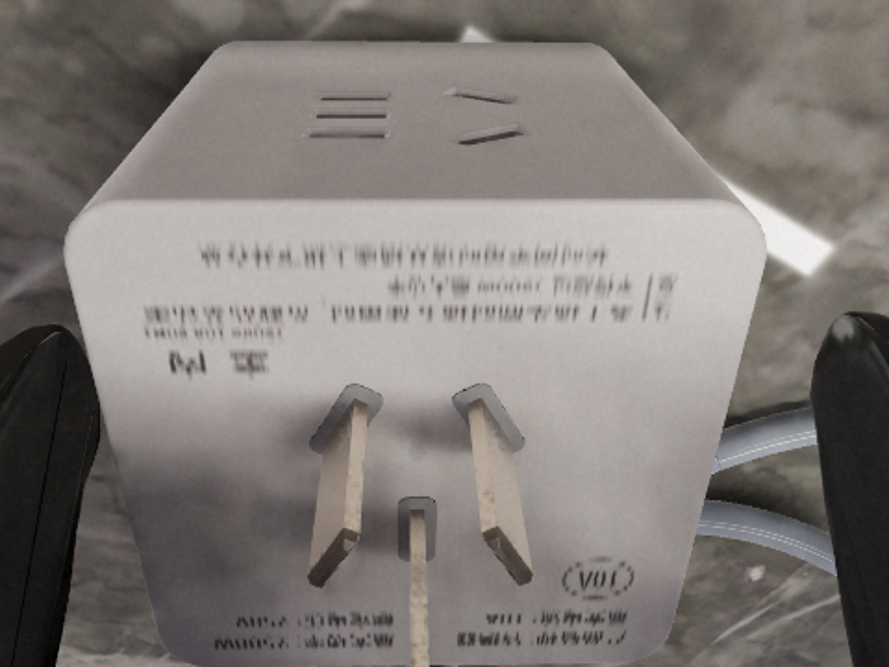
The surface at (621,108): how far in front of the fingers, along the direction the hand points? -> 0.8 cm from the fingertips.
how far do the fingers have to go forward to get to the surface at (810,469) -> Roughly 4.5 cm ahead of the tips.
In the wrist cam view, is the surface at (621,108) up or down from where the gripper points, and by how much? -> Nudge it 3.8 cm up.
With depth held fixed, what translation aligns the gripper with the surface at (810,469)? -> Adjust 7.2 cm to the right and 4.2 cm down.
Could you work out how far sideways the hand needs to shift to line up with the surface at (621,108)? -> I'd say 1.8 cm to the right.
